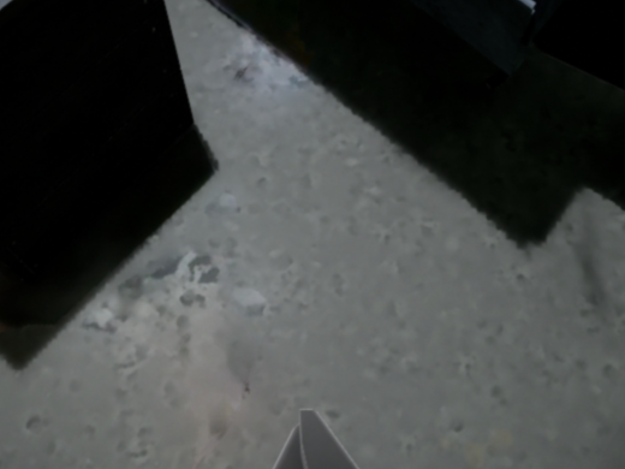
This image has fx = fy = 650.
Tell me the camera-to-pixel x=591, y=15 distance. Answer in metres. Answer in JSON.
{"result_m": 0.629}
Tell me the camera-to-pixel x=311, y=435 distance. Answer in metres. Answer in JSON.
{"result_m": 0.102}
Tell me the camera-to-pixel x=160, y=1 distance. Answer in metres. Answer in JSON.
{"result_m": 0.647}
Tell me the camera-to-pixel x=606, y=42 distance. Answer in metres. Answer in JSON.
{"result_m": 0.642}
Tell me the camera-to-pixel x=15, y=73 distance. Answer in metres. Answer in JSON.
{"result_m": 0.547}
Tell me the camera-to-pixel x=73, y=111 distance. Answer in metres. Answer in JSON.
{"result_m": 0.638}
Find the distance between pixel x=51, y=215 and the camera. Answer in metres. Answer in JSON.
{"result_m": 0.711}
